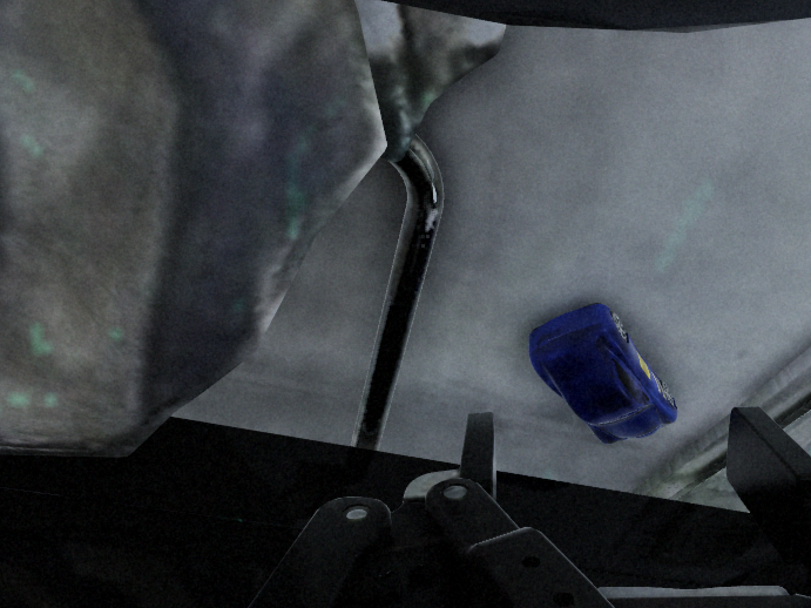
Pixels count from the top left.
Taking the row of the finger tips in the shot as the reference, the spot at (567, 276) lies above it.
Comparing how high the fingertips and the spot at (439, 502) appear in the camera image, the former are higher.
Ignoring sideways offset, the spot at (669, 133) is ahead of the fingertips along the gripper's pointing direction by 1.7 cm.
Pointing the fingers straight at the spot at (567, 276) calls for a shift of 0.8 cm left and 3.6 cm up.
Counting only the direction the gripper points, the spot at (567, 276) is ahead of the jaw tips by 4.0 cm.
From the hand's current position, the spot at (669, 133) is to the right.
